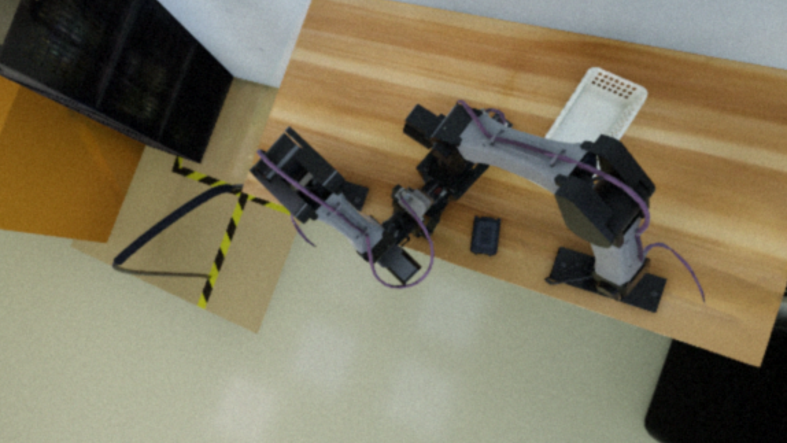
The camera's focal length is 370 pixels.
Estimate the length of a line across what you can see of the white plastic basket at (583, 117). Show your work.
True size ≈ 12.5 cm
Opposite edges: (570, 97), (623, 132)
Size in the image = √((623 - 570)² + (132 - 97)²) = 64 px
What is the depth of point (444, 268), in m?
1.59
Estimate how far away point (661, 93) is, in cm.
81.2
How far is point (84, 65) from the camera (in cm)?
125.9
